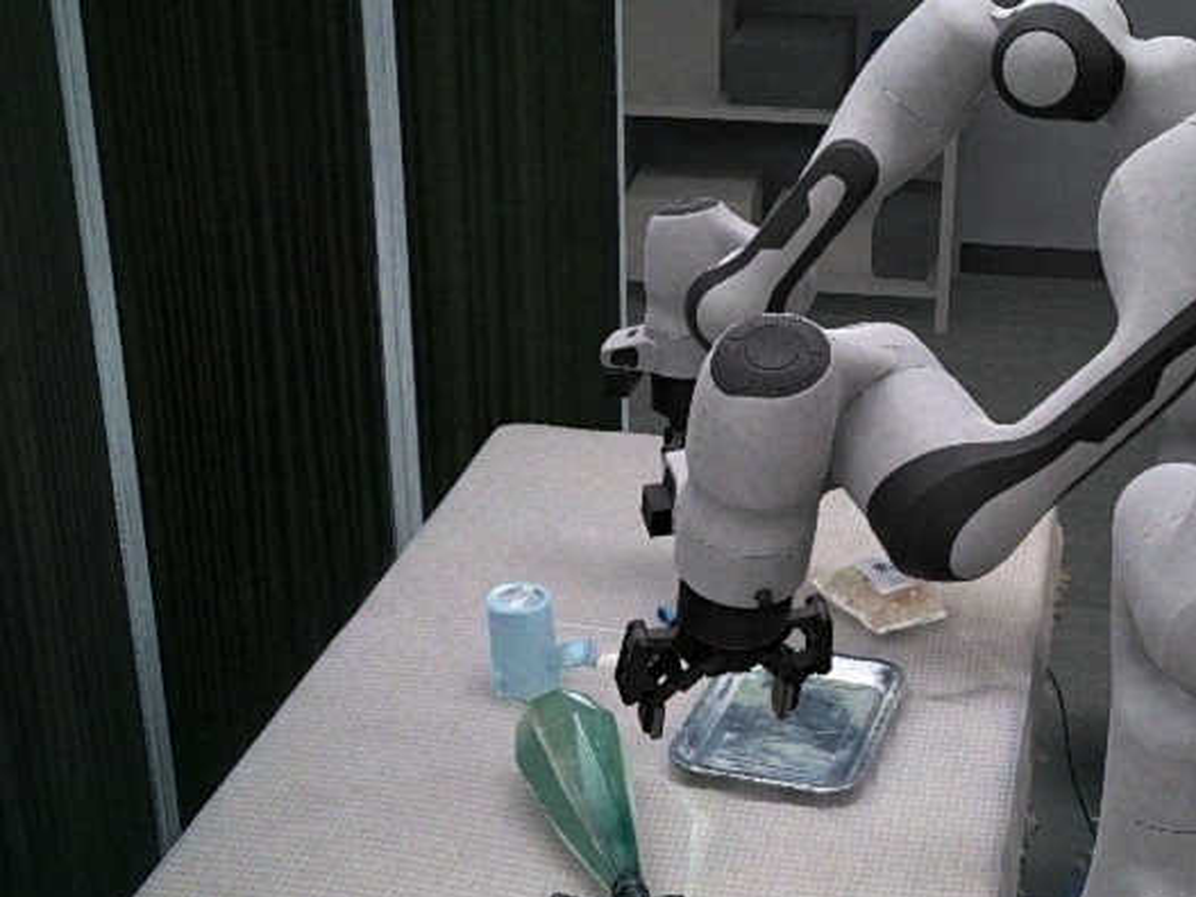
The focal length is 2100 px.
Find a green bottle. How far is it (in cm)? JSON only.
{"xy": [595, 755], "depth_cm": 185.4}
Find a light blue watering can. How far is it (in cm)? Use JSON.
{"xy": [518, 661], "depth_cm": 206.7}
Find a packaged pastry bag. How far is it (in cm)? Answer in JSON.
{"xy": [868, 584], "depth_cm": 222.7}
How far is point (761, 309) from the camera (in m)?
2.043
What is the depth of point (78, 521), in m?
2.346
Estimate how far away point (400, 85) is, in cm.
279.2
